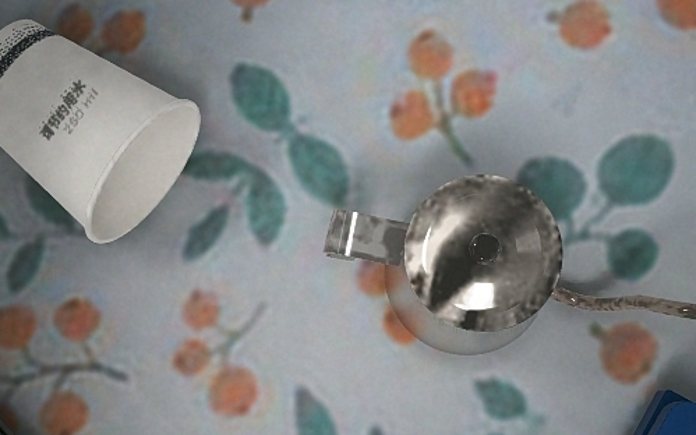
Tell me if the pitcher lid @ [483, 236] is beyond 80cm from the camera. Format: JSON -> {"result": false}
What's the depth of the surface at [624, 328] in this frame, in cm? Format: JSON -> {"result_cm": 68.9}
the depth at the surface at [678, 264], in cm? Format: JSON -> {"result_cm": 69.2}
